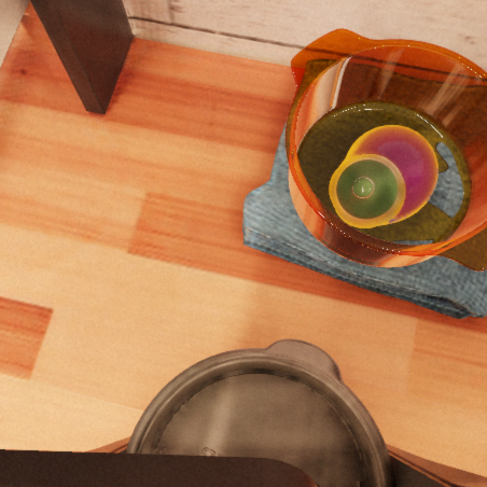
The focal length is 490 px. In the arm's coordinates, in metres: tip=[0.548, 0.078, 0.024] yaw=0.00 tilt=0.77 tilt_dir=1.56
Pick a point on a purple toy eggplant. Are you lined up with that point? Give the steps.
Purple toy eggplant: pixel (405, 177)
Where the gripper would land if it went straight down: (253, 439)
Gap right in the image ~ 0.048 m
Gap up in the image ~ 0.085 m
Image right, in the arm's axes = (cos(yaw), sin(yaw)) = (cos(0.00), sin(0.00)) = (1.000, 0.000)
Image up, in the arm's axes = (-sin(yaw), cos(yaw)) = (0.000, 1.000)
Move = gap right * image right + gap up * image up = 0.048 * (1.000, 0.000) + 0.085 * (0.000, 1.000) = (0.048, 0.085) m
Goal = tip + move = (0.548, 0.078) + (0.048, 0.085) = (0.596, 0.163) m
Length of the move = sqrt(0.048**2 + 0.085**2) = 0.098 m
Lined up (within 0.02 m)? 0.098 >= 0.02, so no
